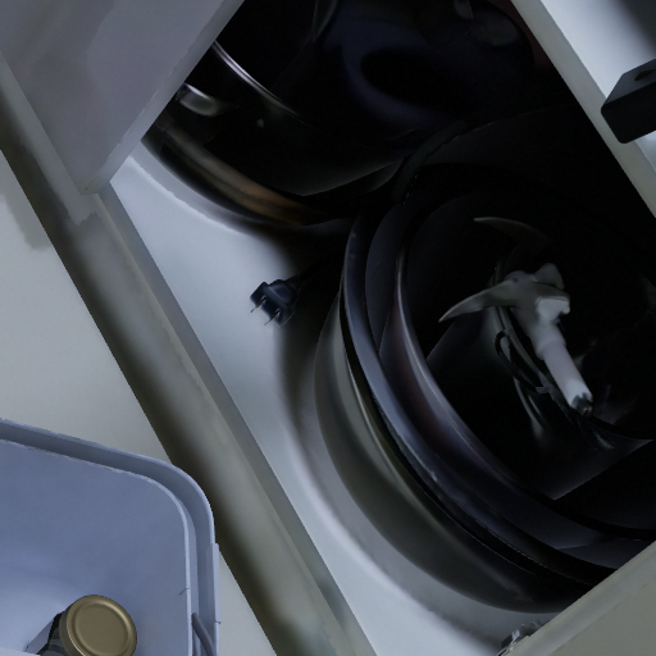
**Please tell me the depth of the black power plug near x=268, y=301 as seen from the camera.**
1.35 meters

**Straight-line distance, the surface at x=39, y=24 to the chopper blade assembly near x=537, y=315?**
0.40 meters

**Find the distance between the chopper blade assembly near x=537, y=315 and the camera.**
1.23 meters

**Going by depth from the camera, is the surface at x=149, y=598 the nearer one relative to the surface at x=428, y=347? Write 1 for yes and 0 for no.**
1

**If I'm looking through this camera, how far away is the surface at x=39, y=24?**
1.35 meters

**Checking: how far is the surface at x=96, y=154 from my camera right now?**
1.32 meters

